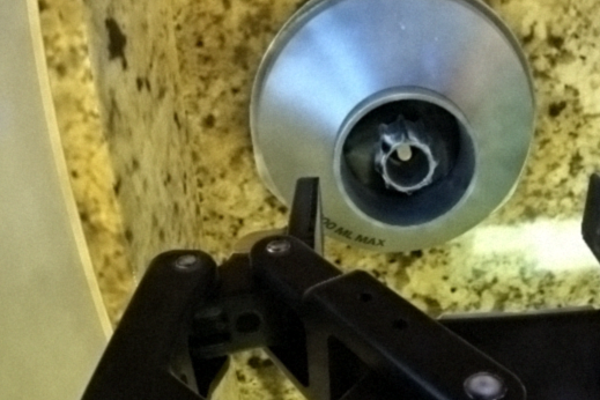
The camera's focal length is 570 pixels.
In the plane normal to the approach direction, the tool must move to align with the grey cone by 1.2 centimetres left and 0.4 centimetres up.
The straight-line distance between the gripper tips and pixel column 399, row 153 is 5.5 centimetres.
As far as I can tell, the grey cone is 22.2 centimetres from the camera.
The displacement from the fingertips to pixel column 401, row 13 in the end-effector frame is 1.0 centimetres left, 4.5 centimetres up and 7.8 centimetres forward.
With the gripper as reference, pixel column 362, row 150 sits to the left.
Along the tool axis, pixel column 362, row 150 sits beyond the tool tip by 6.8 centimetres.
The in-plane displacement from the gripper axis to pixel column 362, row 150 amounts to 2.7 centimetres left and 1.1 centimetres down.
